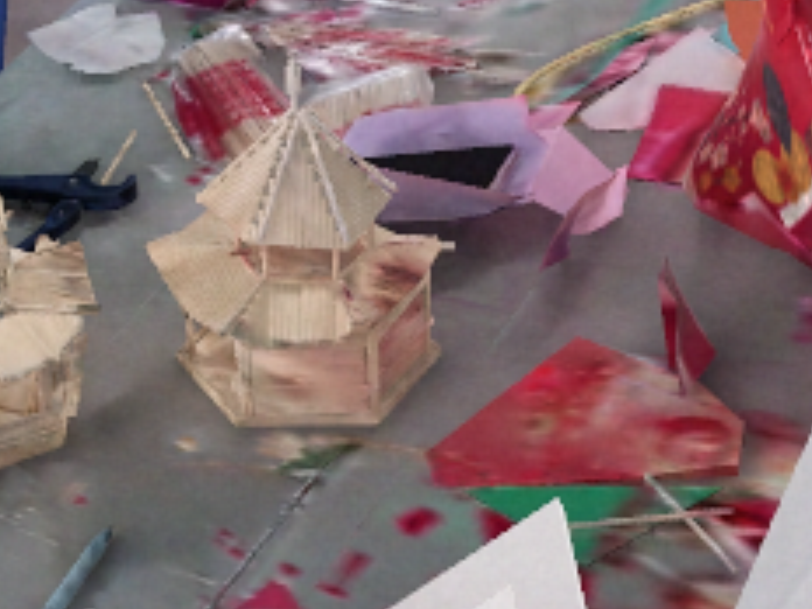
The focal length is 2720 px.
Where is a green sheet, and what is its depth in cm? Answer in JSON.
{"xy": [600, 498], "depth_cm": 205.7}
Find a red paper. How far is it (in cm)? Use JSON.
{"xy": [547, 435], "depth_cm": 211.6}
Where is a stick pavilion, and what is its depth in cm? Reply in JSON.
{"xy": [306, 211], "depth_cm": 207.3}
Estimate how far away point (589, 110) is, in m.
2.467
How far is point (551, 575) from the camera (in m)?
1.205
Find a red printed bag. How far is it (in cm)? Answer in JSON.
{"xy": [771, 145], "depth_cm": 224.4}
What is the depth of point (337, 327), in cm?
208.3
